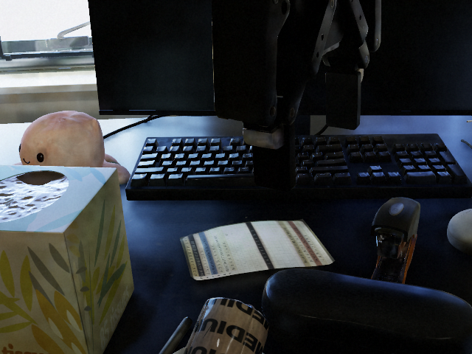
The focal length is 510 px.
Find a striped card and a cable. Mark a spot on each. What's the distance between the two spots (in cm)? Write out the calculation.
Striped card: at (217, 254), depth ~ 54.0 cm
Cable: at (138, 122), depth ~ 96.1 cm
Gap in the image plane ~ 24.6 cm
Depth gap = 96.1 - 54.0 = 42.1 cm
Straight-line distance = sqrt(gap in the image plane**2 + depth gap**2) = sqrt(24.6**2 + 42.1**2) = 48.8 cm
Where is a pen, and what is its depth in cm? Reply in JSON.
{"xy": [187, 323], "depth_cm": 43.9}
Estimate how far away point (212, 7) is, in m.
0.217
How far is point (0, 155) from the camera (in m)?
0.842
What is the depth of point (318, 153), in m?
0.709
